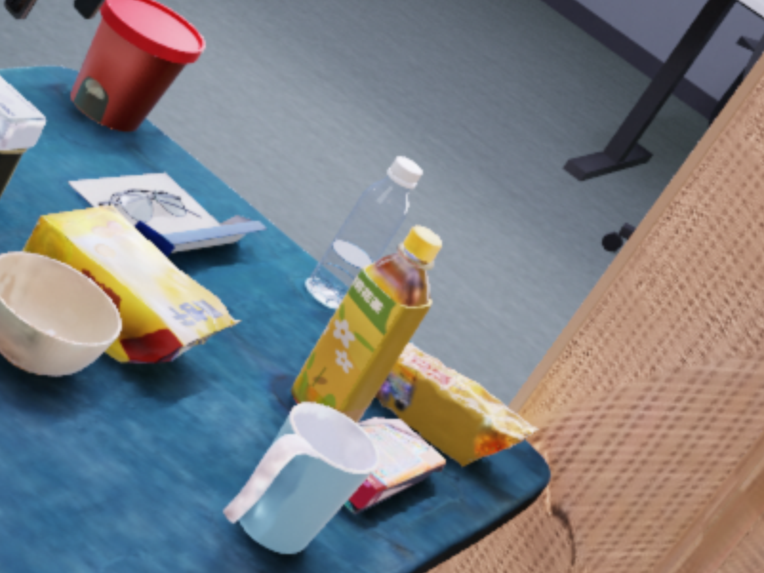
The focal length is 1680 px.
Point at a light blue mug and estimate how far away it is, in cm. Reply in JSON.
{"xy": [315, 440], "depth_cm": 133.1}
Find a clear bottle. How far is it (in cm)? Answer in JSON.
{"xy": [378, 219], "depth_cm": 166.4}
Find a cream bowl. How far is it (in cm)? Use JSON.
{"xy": [42, 315], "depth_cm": 140.3}
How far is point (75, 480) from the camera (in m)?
1.259
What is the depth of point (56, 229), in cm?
143.7
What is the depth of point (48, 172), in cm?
166.1
